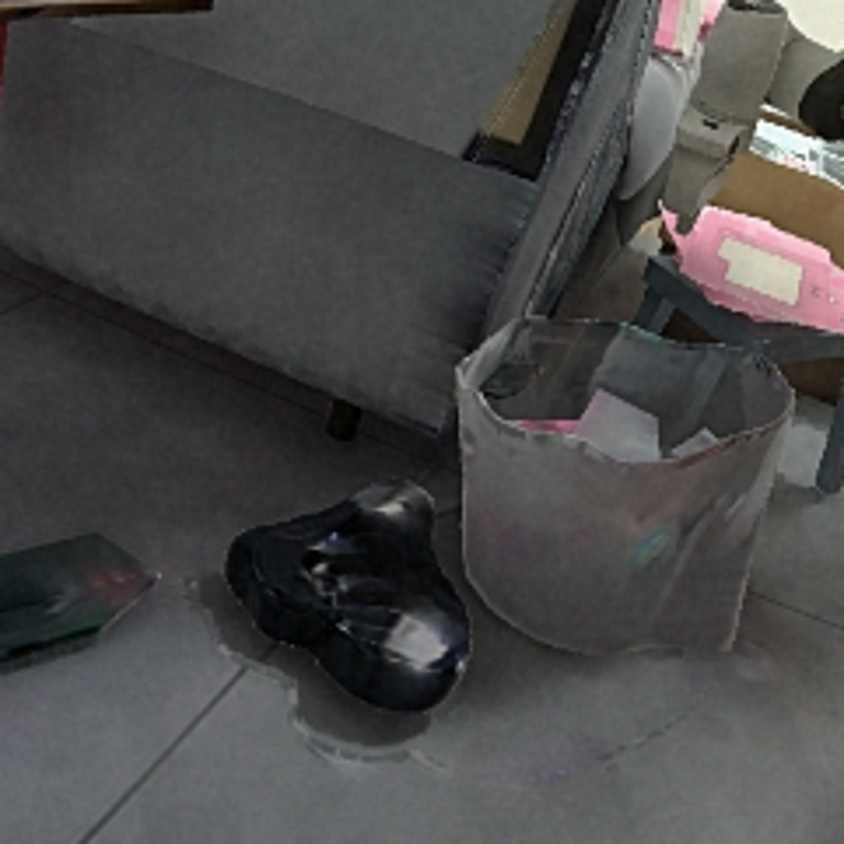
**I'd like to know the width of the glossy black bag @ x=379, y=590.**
Around 17.9 cm across.

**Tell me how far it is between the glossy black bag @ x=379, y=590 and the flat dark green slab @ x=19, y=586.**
About 34.0 cm.

